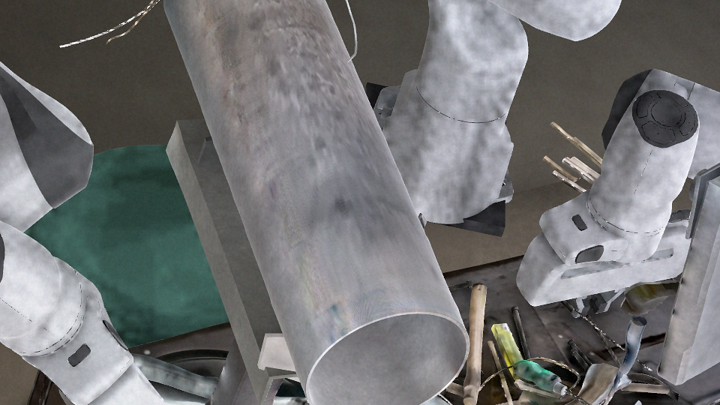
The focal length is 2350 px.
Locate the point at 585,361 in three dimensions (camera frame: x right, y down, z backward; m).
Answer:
(0.243, 0.172, -2.540)

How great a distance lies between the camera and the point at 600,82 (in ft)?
13.355

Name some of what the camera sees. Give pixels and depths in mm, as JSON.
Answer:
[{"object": "long wooden rod", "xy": [472, 395], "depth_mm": 2426}]

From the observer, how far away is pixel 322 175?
1996 millimetres

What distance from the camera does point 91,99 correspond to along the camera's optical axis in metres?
3.733

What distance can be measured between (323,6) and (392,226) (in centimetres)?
29.1

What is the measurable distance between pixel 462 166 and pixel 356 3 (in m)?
1.507

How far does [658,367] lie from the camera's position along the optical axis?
2.008m

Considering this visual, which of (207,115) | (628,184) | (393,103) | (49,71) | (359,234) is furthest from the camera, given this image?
(49,71)

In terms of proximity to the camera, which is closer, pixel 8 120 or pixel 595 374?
pixel 8 120

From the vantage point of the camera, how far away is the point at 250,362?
6.884 feet

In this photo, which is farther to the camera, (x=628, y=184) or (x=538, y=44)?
(x=538, y=44)

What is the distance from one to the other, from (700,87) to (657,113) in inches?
4.58

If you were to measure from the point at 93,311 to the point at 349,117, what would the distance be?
0.278m

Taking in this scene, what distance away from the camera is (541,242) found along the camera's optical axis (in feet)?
8.152

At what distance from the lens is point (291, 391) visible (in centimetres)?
238.8

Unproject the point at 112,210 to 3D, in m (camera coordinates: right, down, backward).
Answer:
(-0.309, 0.010, -2.940)

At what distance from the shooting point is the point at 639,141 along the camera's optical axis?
2.380m
